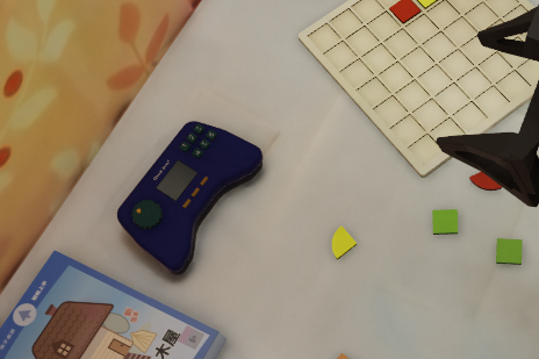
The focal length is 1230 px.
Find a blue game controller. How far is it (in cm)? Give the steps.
Position in the image: (177, 177)
Opposite edges: (143, 250), (231, 133)
Apparent span = sqrt((231 - 143)^2 + (250 - 133)^2) = 146 px
Physical span ≈ 14.3 cm
Depth = focal length * physical span / apparent span = 1230 * 14.3 / 146 = 120.5 cm
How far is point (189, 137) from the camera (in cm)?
123.1
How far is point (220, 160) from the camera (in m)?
1.227
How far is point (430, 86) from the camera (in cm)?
130.4
